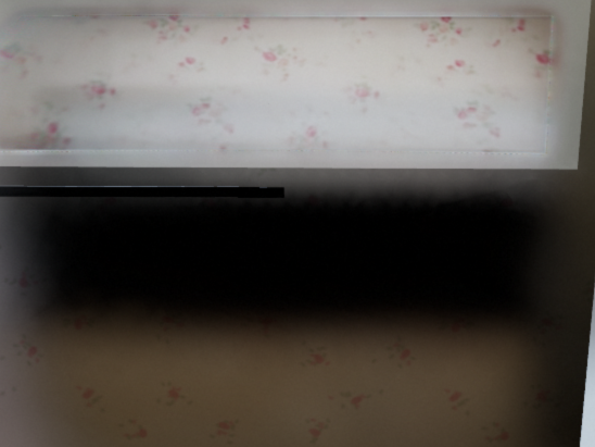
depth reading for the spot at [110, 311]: 12 feet.
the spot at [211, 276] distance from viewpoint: 12 feet.
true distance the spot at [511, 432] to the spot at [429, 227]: 2 feet.
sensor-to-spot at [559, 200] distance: 12 feet.
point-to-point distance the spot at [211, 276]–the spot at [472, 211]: 2 feet.
